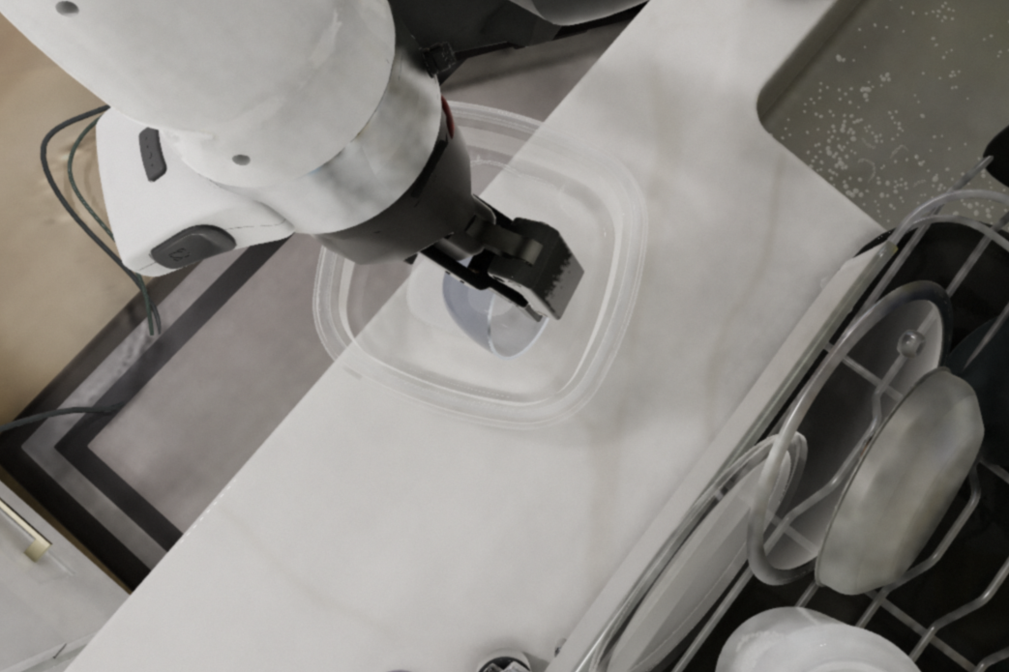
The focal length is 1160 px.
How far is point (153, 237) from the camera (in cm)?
40.9
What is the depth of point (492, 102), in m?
1.615
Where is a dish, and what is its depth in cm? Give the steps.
Location: (880, 484)
Endpoints: (841, 592), (963, 380)
Span in pixels = sqrt((963 - 841)^2 + (592 - 380)^2) = 245 px
Actual span: about 11.3 cm
Depth = focal length * actual span / span in pixels = 1160 * 11.3 / 245 = 53.5 cm
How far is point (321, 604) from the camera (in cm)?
64.4
